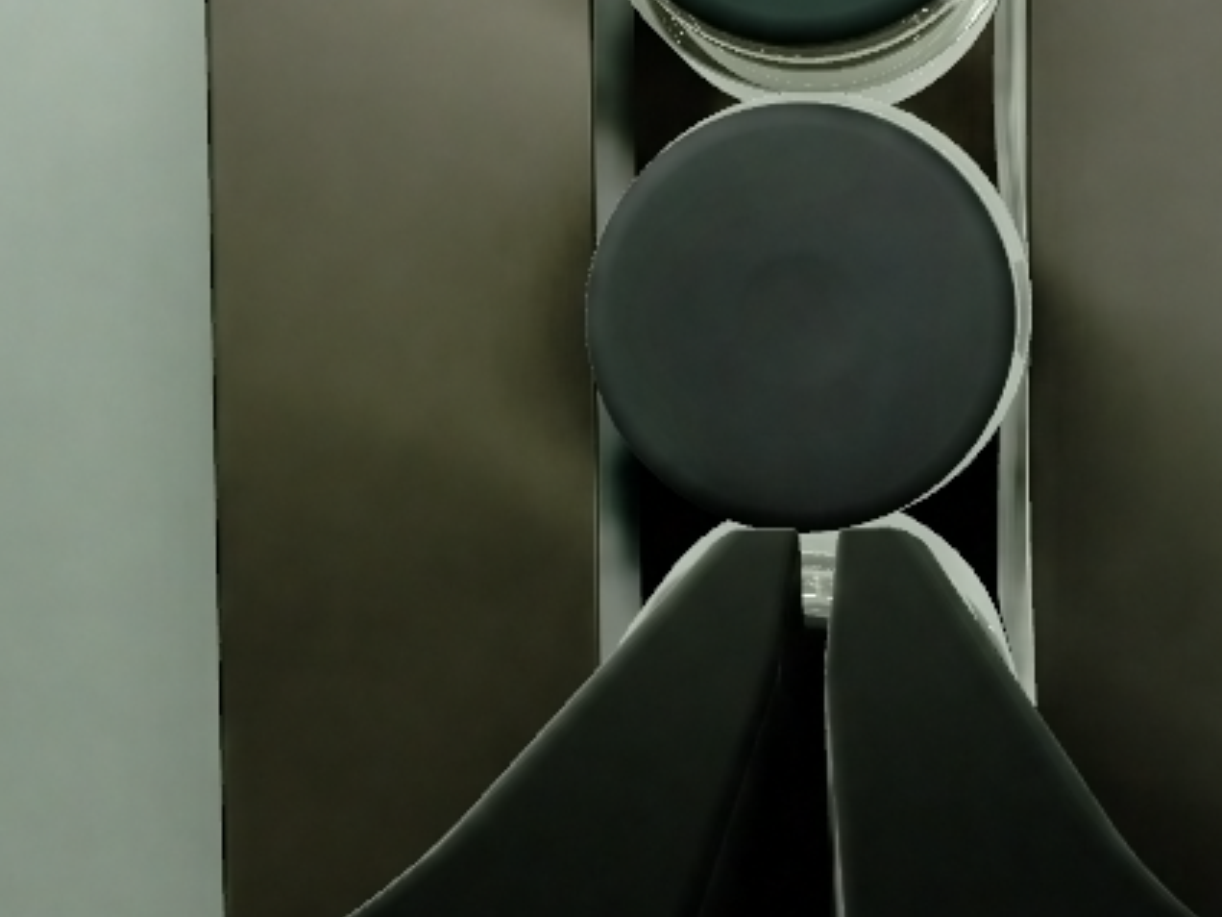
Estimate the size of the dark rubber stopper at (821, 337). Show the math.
Real span ≈ 1.9 cm
Edges: (648, 164), (953, 469)
Span in pixels = √((953 - 648)² + (469 - 164)²) = 431 px
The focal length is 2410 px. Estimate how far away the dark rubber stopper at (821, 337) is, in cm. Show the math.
Distance from the camera = focal length · real span / span in pixels = 2410 · 1.9 / 431 = 10.6 cm
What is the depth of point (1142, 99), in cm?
11.9
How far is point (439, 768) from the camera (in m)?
0.121
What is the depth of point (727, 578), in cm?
8.5
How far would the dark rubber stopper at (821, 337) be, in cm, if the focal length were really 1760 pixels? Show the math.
Distance from the camera = focal length · real span / span in pixels = 1760 · 1.9 / 431 = 7.8 cm
